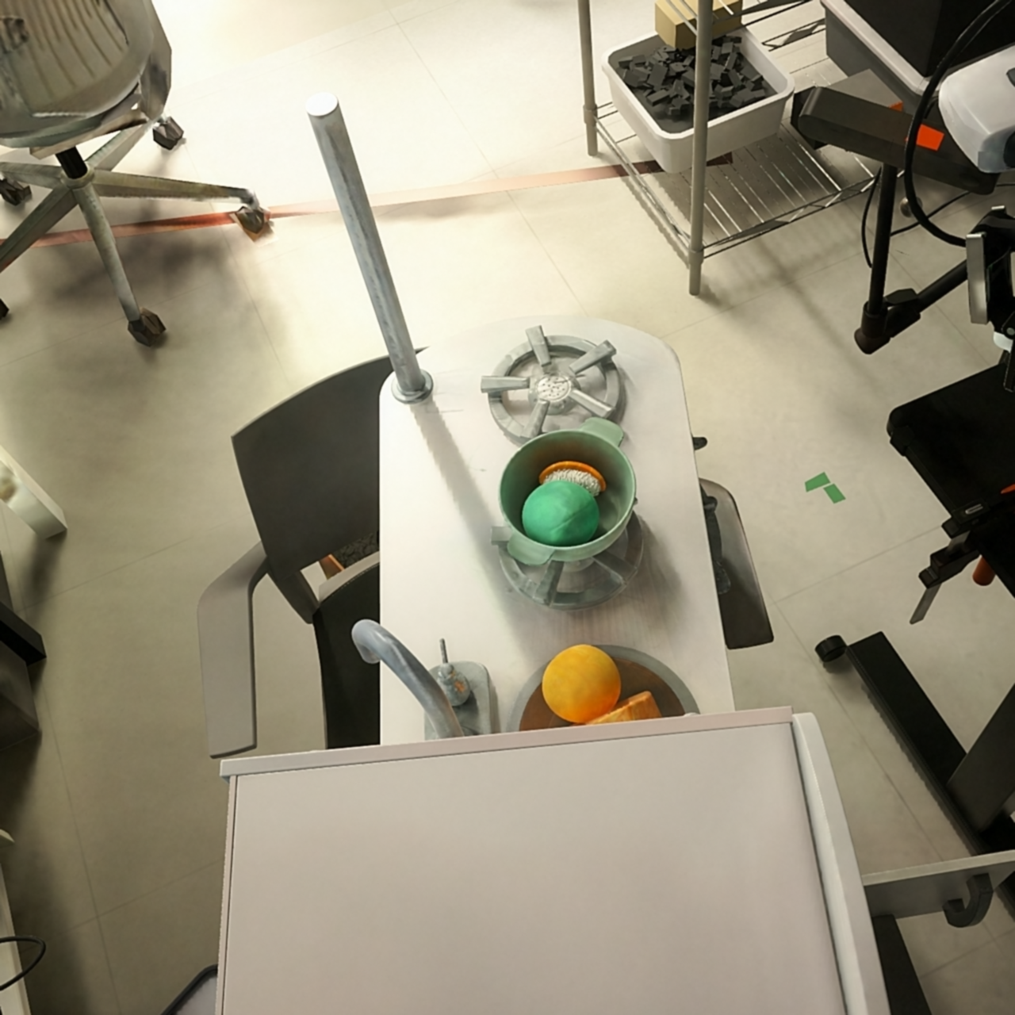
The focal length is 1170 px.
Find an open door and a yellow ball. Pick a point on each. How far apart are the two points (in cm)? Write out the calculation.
Open door: at (947, 886), depth ≈ 102.6 cm
Yellow ball: at (595, 683), depth ≈ 94.8 cm
Offset in the image plane ≈ 36.9 cm
Depth offset = 102.6 − 94.8 = 7.8 cm
Distance = √(offset in the image plane² + depth offset²) = √(36.9² + 7.8²) = 37.7 cm
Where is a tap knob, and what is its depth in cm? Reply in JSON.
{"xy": [457, 685], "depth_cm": 96.1}
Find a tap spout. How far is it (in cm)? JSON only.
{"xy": [412, 674], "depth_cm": 85.2}
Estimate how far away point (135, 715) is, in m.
2.004
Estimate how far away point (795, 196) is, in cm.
246.2
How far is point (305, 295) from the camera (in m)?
2.470
